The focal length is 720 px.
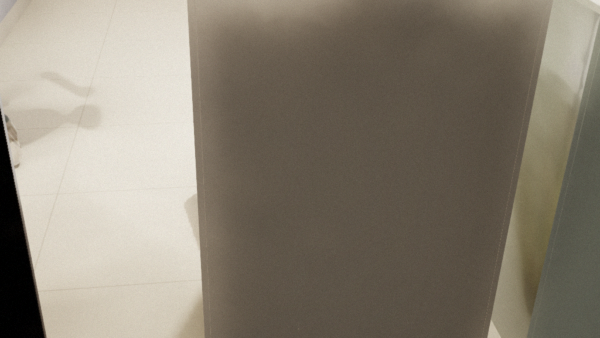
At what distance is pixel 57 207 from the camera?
2590 millimetres

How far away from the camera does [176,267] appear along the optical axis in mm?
2286

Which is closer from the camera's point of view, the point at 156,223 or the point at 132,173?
the point at 156,223

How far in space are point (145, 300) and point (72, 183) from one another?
31.36 inches

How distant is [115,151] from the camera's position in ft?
9.77

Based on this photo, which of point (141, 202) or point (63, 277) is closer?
point (63, 277)

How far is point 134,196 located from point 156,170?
0.20 m

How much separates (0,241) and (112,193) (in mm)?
1182

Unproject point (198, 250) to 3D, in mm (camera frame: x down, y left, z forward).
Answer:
(269, 333, 2369)

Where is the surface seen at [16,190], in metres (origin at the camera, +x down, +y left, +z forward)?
(0.043, 0.572, 1.450)

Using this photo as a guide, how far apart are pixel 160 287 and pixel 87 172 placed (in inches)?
32.11

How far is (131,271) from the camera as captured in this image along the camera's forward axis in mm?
2266

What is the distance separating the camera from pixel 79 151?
297.6 cm

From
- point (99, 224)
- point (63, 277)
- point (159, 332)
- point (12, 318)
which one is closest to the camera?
point (12, 318)

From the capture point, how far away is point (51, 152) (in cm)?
295.8

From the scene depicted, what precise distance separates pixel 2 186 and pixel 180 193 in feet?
4.13

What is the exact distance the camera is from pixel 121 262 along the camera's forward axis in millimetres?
2306

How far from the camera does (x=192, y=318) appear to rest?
2.08 m

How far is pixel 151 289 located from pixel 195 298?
145 millimetres

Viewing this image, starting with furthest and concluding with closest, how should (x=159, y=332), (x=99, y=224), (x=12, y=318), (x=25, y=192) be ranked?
(x=25, y=192) → (x=99, y=224) → (x=159, y=332) → (x=12, y=318)

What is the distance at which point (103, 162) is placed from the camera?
289.4cm

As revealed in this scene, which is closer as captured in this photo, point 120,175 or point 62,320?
point 62,320

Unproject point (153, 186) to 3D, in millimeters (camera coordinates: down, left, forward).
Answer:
(68, 556, 2729)
